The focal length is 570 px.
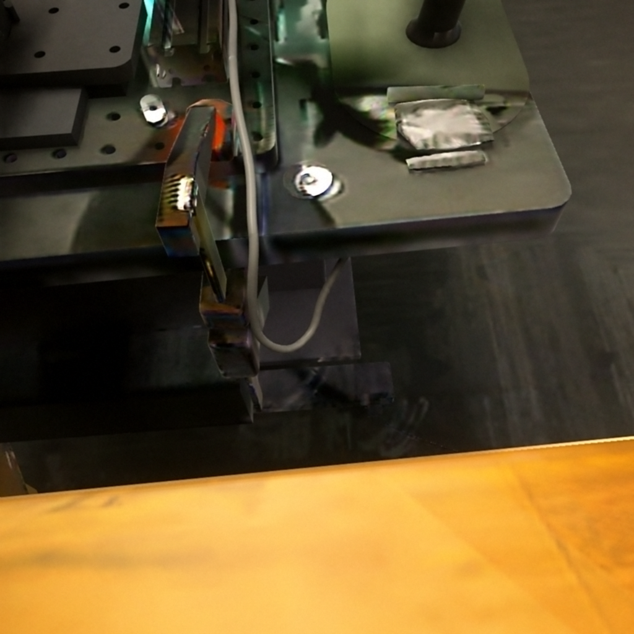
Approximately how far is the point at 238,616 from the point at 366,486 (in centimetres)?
4.1

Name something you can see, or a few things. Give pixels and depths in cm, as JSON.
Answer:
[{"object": "pale flat strip", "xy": [467, 156], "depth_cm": 29.2}, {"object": "small white disc", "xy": [300, 189], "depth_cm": 28.9}]

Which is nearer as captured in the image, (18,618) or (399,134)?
(18,618)

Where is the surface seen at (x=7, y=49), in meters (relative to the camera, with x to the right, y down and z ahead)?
(-0.165, -0.143, 0.306)

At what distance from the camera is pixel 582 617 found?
124 millimetres

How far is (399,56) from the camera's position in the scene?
13.36 inches

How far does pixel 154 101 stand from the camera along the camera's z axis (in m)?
0.307

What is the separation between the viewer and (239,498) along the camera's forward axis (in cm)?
14.0

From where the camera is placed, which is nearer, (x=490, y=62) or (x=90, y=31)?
(x=90, y=31)

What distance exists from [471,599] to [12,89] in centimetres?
32.5

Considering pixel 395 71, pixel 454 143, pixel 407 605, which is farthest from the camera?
pixel 395 71

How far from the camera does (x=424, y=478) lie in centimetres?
14.1

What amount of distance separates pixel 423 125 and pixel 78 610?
258 mm

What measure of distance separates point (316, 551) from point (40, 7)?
0.340 meters

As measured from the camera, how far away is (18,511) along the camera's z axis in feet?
0.462

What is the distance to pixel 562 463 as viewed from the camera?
0.463 ft

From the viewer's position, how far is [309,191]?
0.944 ft

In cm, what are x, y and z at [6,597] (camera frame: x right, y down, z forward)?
(-7.1, 6.4, 13.1)
